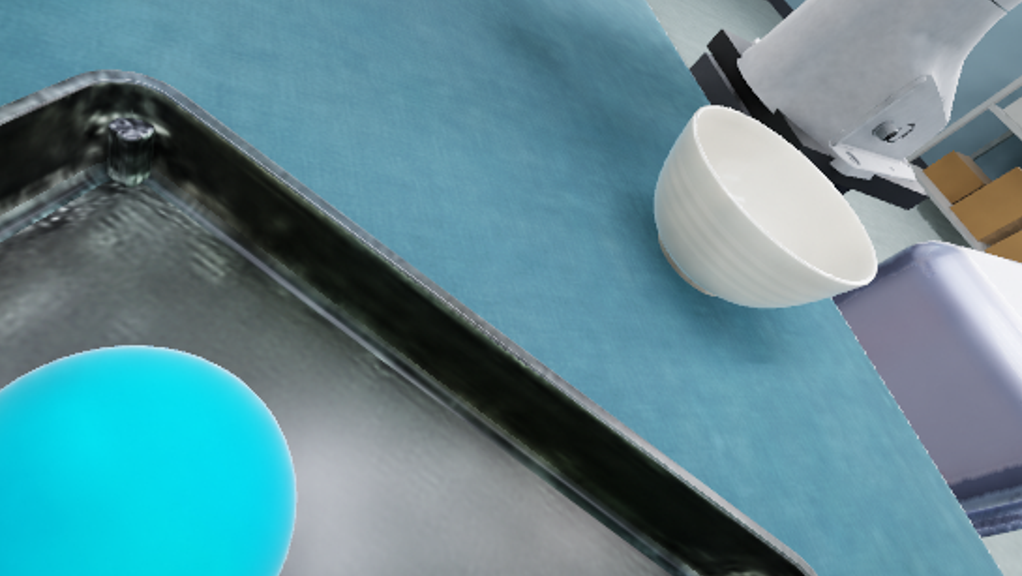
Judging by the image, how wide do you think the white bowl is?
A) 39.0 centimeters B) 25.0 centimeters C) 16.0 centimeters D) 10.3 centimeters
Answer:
D) 10.3 centimeters
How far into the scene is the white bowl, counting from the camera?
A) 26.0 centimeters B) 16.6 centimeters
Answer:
A) 26.0 centimeters
